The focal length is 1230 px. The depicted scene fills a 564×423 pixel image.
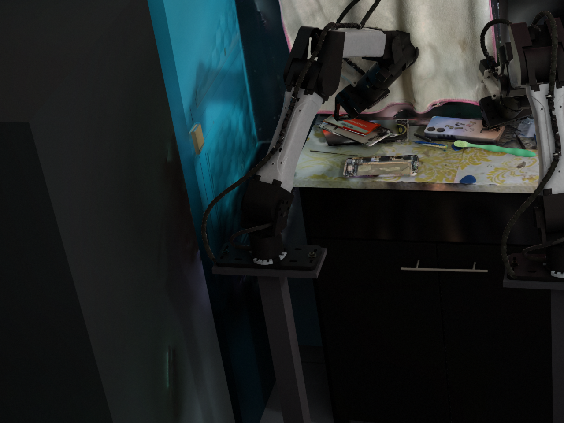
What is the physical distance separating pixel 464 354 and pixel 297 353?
0.454 metres

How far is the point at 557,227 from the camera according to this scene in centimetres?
217.0

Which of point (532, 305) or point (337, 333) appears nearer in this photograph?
point (532, 305)

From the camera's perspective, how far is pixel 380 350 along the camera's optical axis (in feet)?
9.292

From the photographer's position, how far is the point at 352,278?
2736 mm

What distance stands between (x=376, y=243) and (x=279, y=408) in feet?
2.113

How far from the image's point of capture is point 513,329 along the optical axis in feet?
8.863

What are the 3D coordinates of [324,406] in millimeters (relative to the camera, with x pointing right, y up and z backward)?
(105, -487, -3084)

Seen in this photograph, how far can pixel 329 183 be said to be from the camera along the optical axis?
102.54 inches

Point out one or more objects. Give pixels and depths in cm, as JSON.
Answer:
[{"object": "pastel phone", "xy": [439, 127], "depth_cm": 269.7}, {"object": "green toothbrush", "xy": [521, 152], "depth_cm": 257.0}, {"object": "phone battery", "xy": [359, 128], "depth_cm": 274.1}, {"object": "disassembled smartphone", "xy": [405, 166], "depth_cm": 260.3}]

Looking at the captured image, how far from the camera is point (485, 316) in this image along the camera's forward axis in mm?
2700

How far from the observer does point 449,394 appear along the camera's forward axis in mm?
2855

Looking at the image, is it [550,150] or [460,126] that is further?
[460,126]

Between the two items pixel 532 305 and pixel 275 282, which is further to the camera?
pixel 532 305

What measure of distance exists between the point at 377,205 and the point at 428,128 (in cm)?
22.4

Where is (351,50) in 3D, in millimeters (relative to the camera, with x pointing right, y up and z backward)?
(137, 318, -2425)

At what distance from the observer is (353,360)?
2872 mm

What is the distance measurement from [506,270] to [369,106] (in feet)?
1.859
